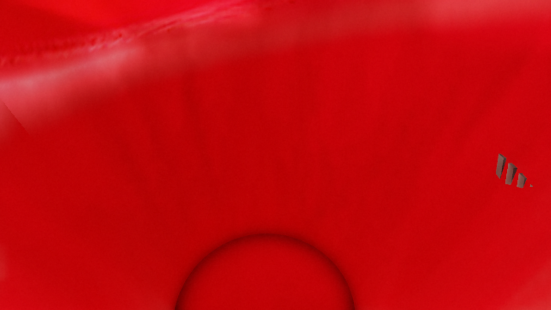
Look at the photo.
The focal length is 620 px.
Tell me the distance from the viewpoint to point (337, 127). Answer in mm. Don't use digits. One hundred thirty-one millimetres
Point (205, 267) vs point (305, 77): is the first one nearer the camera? No
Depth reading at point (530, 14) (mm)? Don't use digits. Eighty-two millimetres
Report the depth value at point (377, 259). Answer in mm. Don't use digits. One hundred forty-three millimetres
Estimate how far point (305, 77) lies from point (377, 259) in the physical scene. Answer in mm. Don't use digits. Forty-eight millimetres
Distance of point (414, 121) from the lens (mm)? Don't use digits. One hundred fourteen millimetres
